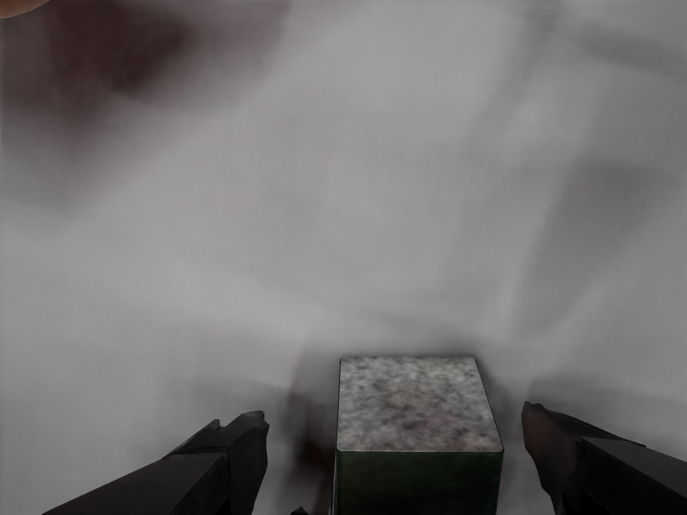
In three-dimensional space, how far apart are pixel column 584, row 216 and pixel column 549, row 247 in mm?
11
From the camera's point of view, is pixel column 584, row 216 or pixel column 33, row 404 farther away?
pixel column 33, row 404
Work out how far pixel column 33, row 404 is from pixel column 645, row 51. Answer in mm.
181
